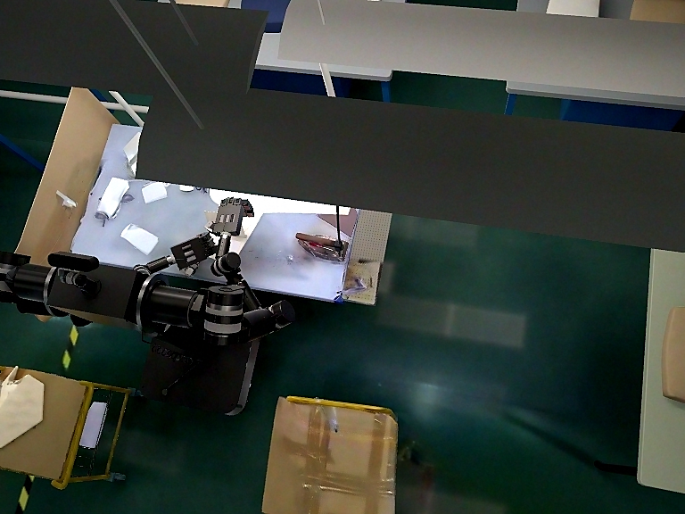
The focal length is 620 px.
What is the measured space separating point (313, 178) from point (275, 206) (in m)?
1.817

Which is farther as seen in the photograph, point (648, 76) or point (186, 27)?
point (648, 76)

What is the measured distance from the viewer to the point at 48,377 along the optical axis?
10.101 ft

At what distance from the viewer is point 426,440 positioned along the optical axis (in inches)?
129.55

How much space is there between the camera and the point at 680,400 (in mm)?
2425

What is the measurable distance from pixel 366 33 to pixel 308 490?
1.976 metres

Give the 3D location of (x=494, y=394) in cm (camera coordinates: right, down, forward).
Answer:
(81.4, 73.7, 331.3)

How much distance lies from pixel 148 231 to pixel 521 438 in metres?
2.166

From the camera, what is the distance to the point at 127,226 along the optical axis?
2.993m

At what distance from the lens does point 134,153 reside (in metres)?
3.069

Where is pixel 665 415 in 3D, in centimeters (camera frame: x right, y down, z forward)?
(128.0, 62.7, 245.2)

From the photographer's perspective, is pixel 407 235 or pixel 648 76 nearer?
pixel 648 76

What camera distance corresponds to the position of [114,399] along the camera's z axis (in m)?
3.572

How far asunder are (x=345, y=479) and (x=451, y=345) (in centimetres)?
101.6

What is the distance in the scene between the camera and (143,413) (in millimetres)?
3527

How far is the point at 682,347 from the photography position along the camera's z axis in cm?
246.6

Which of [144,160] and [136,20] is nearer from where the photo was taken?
[144,160]
